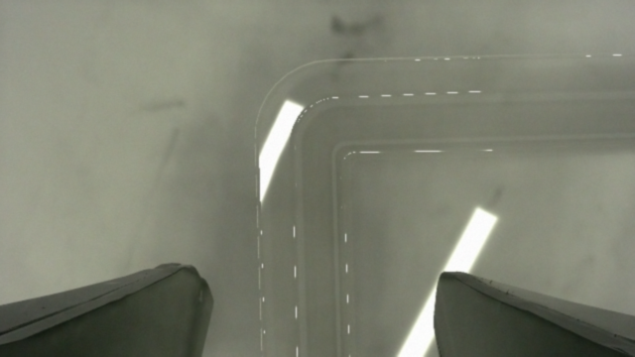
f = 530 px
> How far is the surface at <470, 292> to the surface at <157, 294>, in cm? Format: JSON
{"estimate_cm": 4.9}
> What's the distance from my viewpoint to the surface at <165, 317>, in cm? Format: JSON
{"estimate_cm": 8.5}
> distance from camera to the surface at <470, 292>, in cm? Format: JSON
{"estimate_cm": 8.5}
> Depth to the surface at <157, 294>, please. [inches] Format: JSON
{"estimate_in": 3.2}
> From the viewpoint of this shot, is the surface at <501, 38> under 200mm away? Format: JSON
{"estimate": true}
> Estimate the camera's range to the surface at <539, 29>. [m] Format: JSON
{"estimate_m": 0.144}
